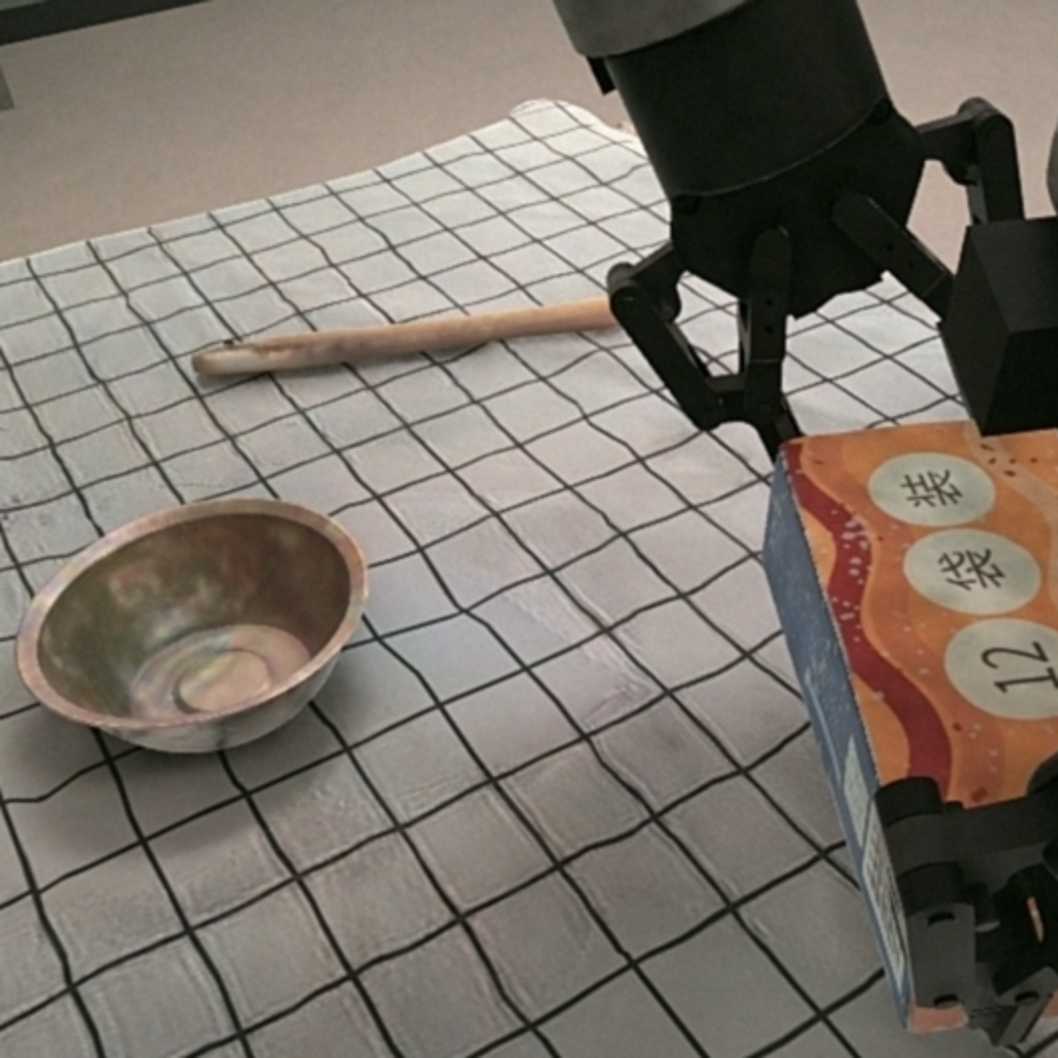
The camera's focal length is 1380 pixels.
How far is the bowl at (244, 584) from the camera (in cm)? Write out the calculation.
Physical span ~ 12.9 cm
Opposite edges: (20, 624), (356, 624)
Apparent span = 356 - 20 = 336 px
Distance from the camera = focal length * physical span / apparent span = 1380 * 12.9 / 336 = 53.0 cm
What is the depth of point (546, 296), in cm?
79.6
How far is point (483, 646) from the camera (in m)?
0.567
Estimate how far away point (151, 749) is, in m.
0.531
